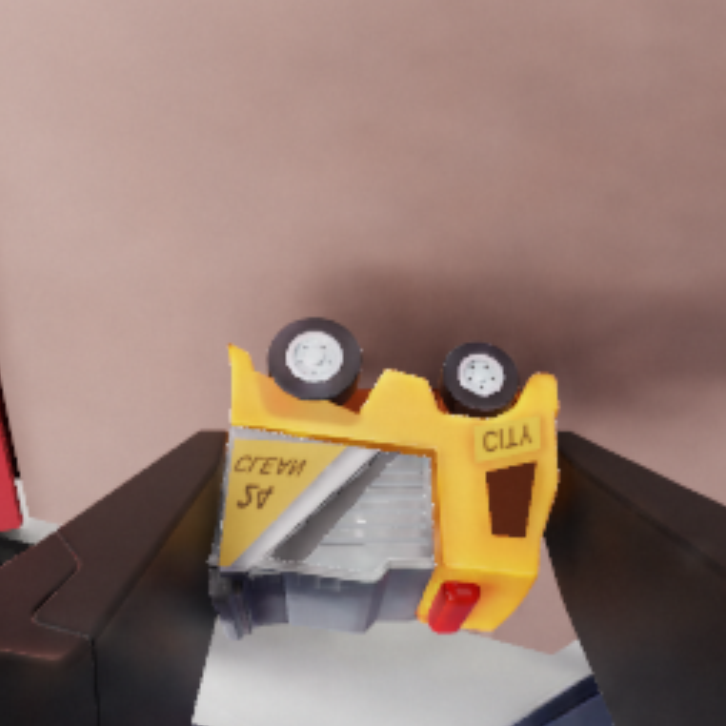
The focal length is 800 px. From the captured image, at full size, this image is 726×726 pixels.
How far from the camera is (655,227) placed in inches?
3.98

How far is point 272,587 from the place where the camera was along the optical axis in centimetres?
9.8

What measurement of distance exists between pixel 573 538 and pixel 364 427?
27 millimetres

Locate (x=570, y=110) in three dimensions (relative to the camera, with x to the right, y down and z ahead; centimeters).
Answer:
(2.3, -2.9, 8.8)

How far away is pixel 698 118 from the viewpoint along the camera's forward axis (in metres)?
0.088

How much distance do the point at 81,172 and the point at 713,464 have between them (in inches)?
4.42

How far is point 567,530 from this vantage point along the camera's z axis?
0.101 metres

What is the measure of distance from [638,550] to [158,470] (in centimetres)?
5.1

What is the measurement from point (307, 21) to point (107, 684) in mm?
65

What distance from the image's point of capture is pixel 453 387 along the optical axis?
0.339 ft

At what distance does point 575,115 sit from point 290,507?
2.18 inches

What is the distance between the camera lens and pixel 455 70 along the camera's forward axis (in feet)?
0.281

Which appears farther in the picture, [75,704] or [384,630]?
[384,630]

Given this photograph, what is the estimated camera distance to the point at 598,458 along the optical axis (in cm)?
9.9

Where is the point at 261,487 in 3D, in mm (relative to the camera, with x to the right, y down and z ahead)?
(-12, 14, 96)

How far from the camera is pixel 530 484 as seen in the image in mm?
98

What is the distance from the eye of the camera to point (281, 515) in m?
0.095

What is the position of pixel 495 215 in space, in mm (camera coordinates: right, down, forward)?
(17, -19, 103)

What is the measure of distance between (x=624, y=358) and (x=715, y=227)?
2.8 cm
